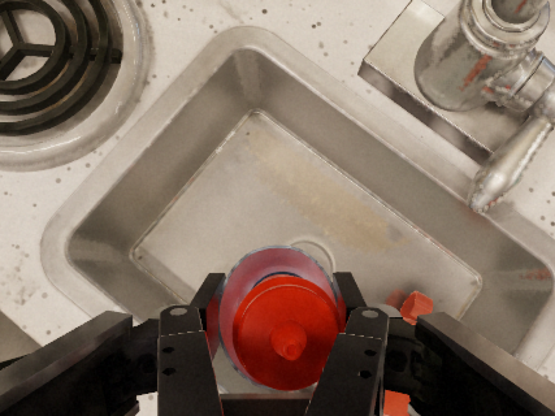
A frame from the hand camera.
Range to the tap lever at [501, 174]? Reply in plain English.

The camera's distance to the tap lever at [501, 174] comes out to 20.0 cm.

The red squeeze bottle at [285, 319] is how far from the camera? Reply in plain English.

The camera sees the red squeeze bottle at [285, 319] at a depth of 12.5 cm.

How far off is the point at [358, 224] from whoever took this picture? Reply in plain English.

The image puts the point at [358, 224] at a depth of 29.9 cm.

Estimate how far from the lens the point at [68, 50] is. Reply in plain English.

The estimated depth of the point at [68, 50] from the camera is 23.6 cm.

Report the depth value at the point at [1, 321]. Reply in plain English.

The distance between the lens and the point at [1, 321] is 77.4 cm.

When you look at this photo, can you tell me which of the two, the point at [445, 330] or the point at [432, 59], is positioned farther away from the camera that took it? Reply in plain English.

In this photo, of the point at [445, 330] and the point at [432, 59], the more distant one is the point at [432, 59].

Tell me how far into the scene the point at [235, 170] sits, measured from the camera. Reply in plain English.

From the lens, the point at [235, 170] is about 30.6 cm away.

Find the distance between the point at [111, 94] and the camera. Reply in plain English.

The point at [111, 94] is at a depth of 23.4 cm.

